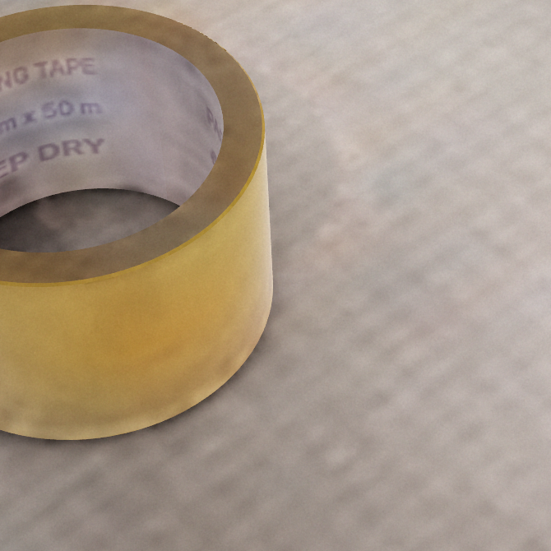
Operator: Along the viewing direction, how far away is point x=428, y=259?
Robot: 467mm
Operator: For this image, determine the depth of point x=307, y=262.
Robot: 468mm
Operator: How far from point x=428, y=259 is point x=465, y=439?
Robot: 58mm
Operator: depth from camera for point x=465, y=439
Robot: 428mm
Operator: For the log: distance between point x=190, y=401 and point x=307, y=262?
Robot: 55mm
Operator: I'd like the distance from the camera to point x=480, y=215.
Robot: 477mm
Operator: From where this photo was taken, how far away is point x=190, y=401?
Robot: 435mm
